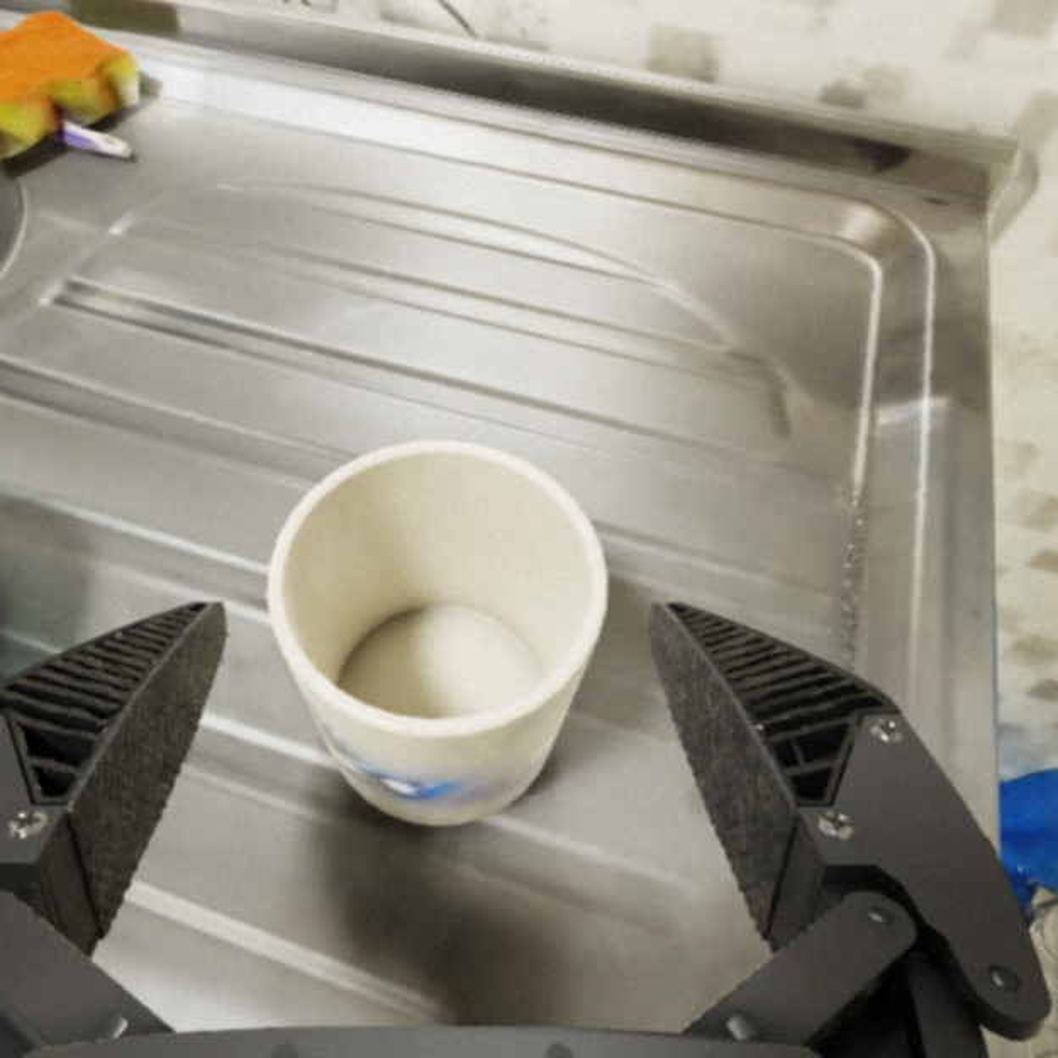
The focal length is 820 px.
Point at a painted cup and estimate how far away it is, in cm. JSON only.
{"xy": [438, 607], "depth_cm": 27.0}
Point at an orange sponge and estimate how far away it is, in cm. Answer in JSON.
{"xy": [60, 77], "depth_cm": 41.5}
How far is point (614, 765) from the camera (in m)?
0.248
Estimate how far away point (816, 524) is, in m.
0.297
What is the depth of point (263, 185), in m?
0.415
